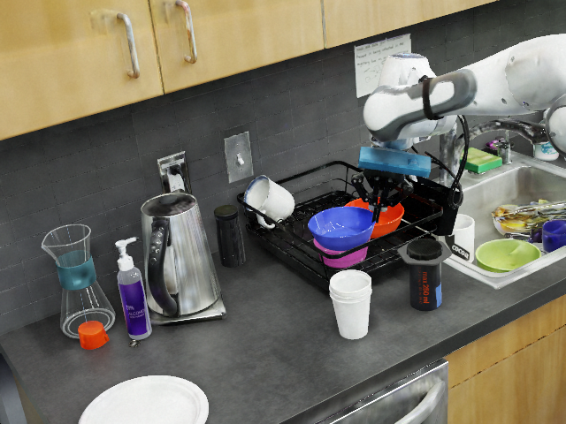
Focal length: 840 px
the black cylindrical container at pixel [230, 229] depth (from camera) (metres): 1.86
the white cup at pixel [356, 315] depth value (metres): 1.57
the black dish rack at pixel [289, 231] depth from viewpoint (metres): 1.76
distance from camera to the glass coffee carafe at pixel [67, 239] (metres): 1.70
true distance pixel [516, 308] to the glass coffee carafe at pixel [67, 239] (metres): 0.91
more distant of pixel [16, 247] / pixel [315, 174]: pixel [315, 174]
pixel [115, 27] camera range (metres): 1.35
